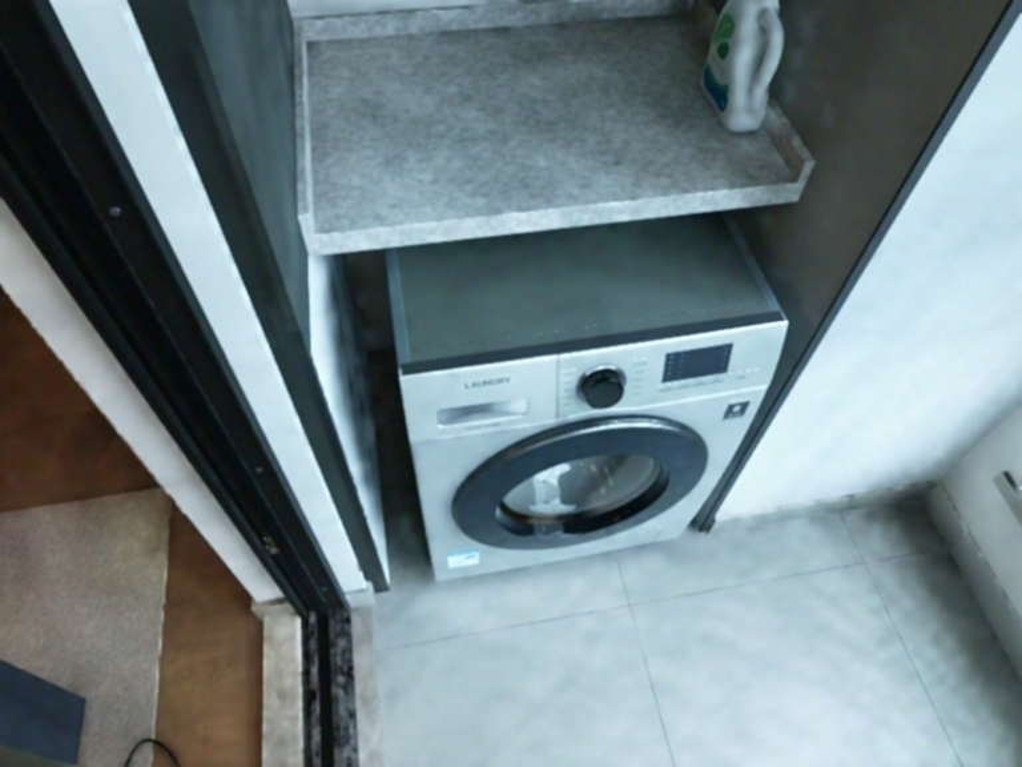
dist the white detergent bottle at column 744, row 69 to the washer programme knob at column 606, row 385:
54.6 centimeters.
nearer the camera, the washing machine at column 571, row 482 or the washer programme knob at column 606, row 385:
The washer programme knob.
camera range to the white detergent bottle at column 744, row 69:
112.2 centimeters.
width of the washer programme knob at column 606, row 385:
6.4 centimeters.
